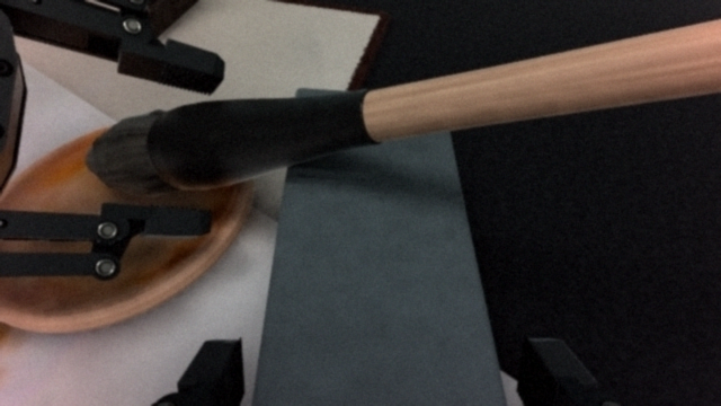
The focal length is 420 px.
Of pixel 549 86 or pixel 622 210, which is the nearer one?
pixel 549 86

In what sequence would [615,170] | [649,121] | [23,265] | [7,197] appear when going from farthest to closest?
[649,121], [615,170], [7,197], [23,265]

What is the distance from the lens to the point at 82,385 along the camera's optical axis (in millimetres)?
128

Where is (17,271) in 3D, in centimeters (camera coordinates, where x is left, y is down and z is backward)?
(8.7, 1.7, -10.5)

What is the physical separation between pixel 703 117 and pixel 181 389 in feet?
0.877

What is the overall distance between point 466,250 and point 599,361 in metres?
0.067

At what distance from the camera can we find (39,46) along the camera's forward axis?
25.6cm

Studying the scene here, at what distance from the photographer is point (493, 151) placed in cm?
20.2

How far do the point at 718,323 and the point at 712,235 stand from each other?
0.042 metres

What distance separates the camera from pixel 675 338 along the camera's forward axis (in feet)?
0.470

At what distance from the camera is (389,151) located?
0.462 feet

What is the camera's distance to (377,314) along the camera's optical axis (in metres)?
0.103

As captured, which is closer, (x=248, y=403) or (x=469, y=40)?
(x=248, y=403)

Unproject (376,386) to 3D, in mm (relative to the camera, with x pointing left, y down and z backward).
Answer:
(-4, 41, -92)

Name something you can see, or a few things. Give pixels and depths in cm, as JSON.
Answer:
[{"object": "brush", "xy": [232, 155], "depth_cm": 12.2}]

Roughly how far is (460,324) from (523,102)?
54mm

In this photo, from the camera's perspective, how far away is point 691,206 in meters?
0.180

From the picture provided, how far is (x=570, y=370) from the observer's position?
0.092m
